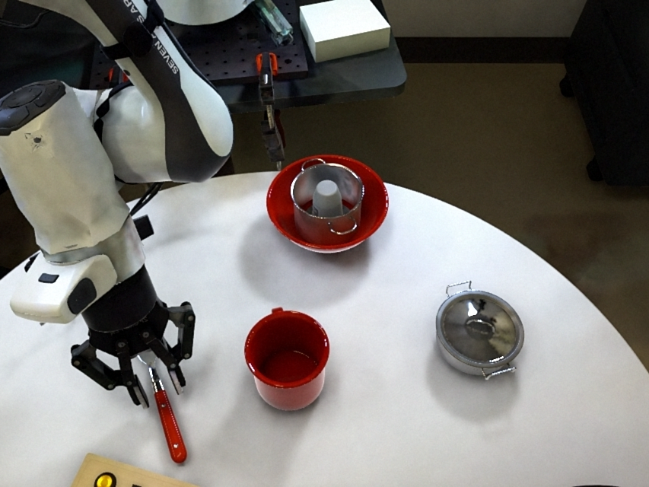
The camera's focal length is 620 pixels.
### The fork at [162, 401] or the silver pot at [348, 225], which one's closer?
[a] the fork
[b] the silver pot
a

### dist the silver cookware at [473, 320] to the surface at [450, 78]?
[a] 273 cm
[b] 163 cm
b

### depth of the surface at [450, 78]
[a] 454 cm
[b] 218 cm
b

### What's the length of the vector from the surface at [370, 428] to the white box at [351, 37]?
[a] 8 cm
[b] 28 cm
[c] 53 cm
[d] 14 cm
c

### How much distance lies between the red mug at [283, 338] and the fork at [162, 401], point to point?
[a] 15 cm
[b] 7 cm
a

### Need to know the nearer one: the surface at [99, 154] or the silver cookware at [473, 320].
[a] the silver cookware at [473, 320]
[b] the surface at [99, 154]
b

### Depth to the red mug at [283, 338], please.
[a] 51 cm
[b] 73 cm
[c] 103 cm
b

